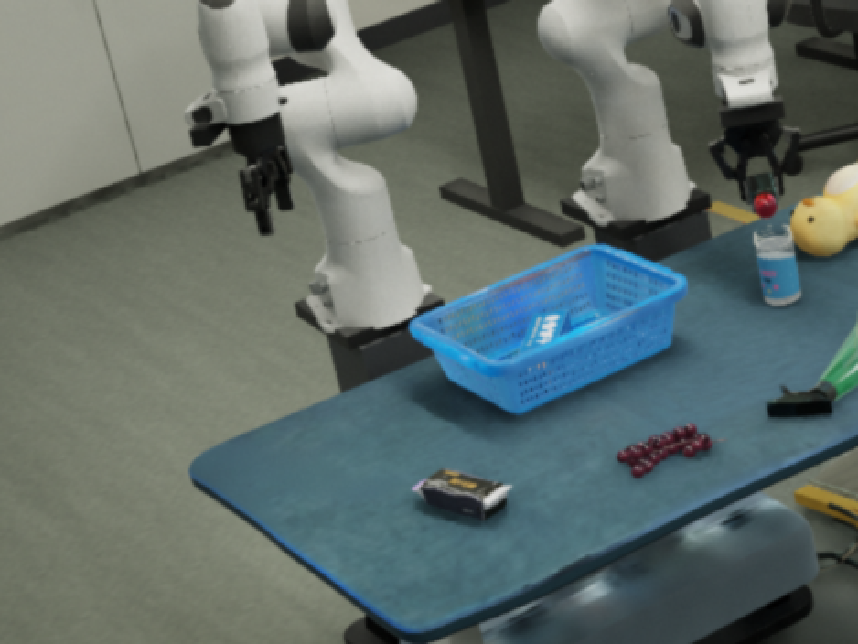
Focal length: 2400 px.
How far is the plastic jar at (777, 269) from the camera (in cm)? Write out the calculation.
Real span ≈ 10.2 cm
Edge pixels: (772, 236), (784, 305)
Span in pixels = √((784 − 772)² + (305 − 236)²) = 70 px
Distance = focal length × real span / span in pixels = 2400 × 10.2 / 70 = 349.7 cm
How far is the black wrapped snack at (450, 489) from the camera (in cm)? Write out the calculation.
Real span ≈ 12.0 cm
Edge pixels: (420, 481), (505, 506)
Span in pixels = √((505 − 420)² + (506 − 481)²) = 89 px
Distance = focal length × real span / span in pixels = 2400 × 12.0 / 89 = 323.6 cm
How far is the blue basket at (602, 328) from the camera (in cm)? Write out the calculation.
Real span ≈ 36.6 cm
Edge pixels: (446, 374), (682, 274)
Span in pixels = √((682 − 446)² + (374 − 274)²) = 256 px
Distance = focal length × real span / span in pixels = 2400 × 36.6 / 256 = 343.1 cm
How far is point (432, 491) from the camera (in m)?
3.124
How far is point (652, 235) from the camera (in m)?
3.878
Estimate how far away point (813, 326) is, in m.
3.429
